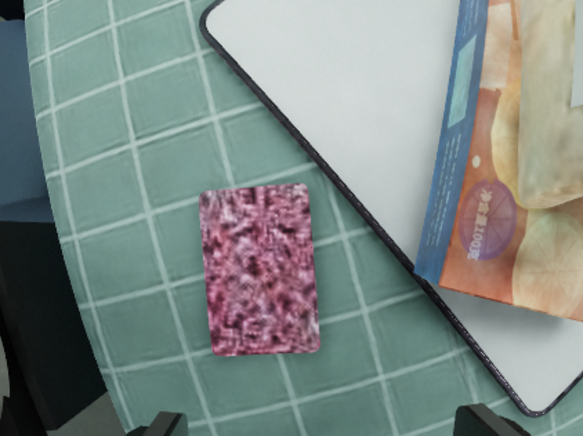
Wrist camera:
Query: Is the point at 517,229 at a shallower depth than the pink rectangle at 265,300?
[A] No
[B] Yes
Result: [B]
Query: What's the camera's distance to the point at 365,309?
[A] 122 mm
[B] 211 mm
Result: [B]
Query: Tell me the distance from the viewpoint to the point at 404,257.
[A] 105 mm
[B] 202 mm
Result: [B]
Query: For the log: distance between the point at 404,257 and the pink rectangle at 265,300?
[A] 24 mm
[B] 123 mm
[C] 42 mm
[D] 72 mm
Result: [D]
